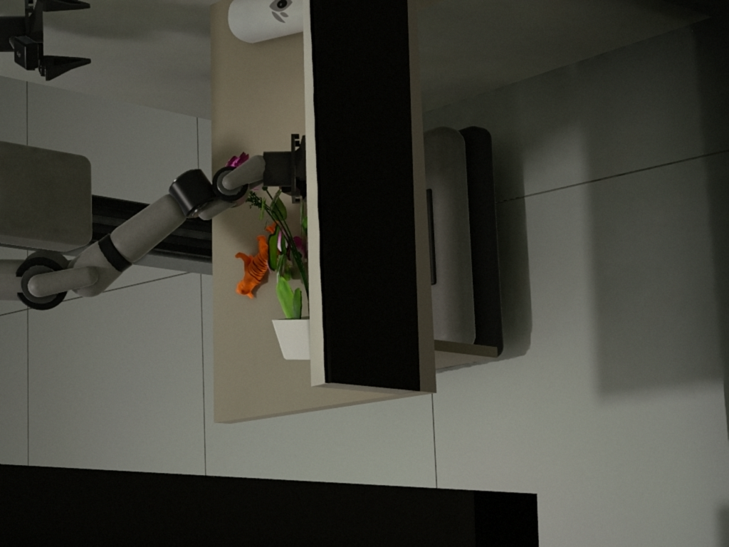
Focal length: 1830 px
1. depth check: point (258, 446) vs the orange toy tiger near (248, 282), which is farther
point (258, 446)
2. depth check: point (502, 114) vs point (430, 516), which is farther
point (502, 114)
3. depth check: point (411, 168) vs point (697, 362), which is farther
point (697, 362)
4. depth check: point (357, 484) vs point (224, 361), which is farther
point (224, 361)
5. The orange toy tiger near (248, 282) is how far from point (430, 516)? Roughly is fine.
0.6 m
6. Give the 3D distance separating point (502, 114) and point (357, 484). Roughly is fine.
1.4 m
